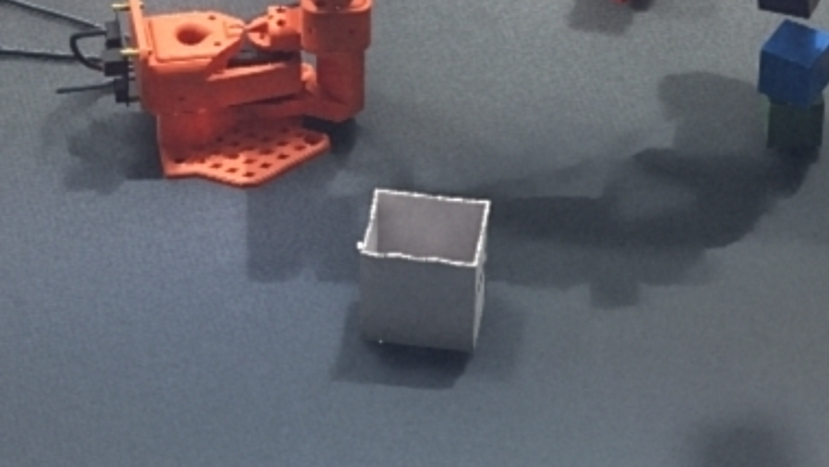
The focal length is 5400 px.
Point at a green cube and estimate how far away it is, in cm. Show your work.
Position in the image: (788, 127)
Edge pixels: (761, 121), (824, 121)
Size in the image = 824 − 761 = 63 px
Real size ≈ 3.2 cm
Distance = focal length × real size ÷ size in the image = 5400 × 3.2 ÷ 63 = 274.3 cm
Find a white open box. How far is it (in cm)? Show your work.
Position in the image: (417, 241)
Edge pixels: (413, 344), (429, 196)
Size in the image = √((429 − 413)² + (344 − 196)²) = 149 px
Real size ≈ 7.4 cm
Distance = focal length × real size ÷ size in the image = 5400 × 7.4 ÷ 149 = 268.2 cm
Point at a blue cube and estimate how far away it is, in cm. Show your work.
Position in the image: (806, 64)
Edge pixels: (782, 100), (809, 28)
Size in the image = √((809 − 782)² + (100 − 28)²) = 77 px
Real size ≈ 3.9 cm
Distance = focal length × real size ÷ size in the image = 5400 × 3.9 ÷ 77 = 273.5 cm
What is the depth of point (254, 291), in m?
2.707
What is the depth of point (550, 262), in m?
2.734
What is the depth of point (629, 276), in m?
2.729
